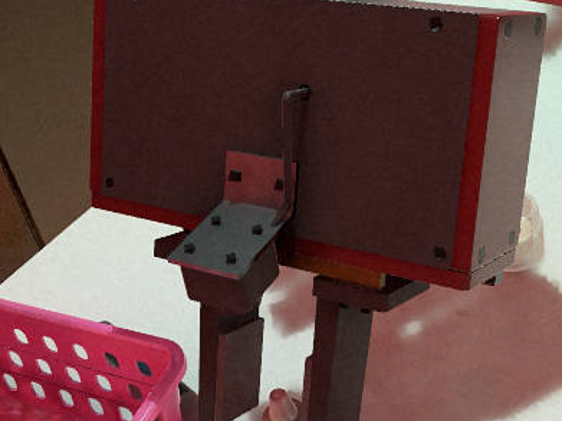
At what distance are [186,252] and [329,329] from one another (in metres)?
0.058

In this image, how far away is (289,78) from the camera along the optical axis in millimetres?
356

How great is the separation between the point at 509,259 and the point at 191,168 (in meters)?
0.111

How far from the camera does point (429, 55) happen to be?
0.331m

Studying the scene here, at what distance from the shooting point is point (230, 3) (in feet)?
1.191

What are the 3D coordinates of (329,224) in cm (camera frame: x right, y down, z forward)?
(1.6, 0.5, 35.8)

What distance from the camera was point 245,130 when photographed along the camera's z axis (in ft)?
1.208

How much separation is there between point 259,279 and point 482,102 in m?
0.089

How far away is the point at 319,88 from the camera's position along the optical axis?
351 mm

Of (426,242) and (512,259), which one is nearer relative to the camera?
(426,242)

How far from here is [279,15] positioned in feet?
1.163

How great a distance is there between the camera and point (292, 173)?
35.9 cm

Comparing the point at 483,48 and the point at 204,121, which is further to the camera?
the point at 204,121

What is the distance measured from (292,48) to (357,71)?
0.024 m

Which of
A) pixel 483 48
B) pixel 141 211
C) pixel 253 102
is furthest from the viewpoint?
pixel 141 211

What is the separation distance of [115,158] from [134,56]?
3.8 centimetres

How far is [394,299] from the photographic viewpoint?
0.361m

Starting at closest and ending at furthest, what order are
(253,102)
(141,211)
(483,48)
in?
(483,48), (253,102), (141,211)

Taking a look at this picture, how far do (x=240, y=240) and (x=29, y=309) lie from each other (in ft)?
0.526

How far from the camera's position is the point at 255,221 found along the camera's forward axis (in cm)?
36.1

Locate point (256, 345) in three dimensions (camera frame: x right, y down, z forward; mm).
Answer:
(-9, 51, 418)

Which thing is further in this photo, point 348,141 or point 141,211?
point 141,211

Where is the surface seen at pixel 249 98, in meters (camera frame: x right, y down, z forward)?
(-0.010, -0.037, 0.365)
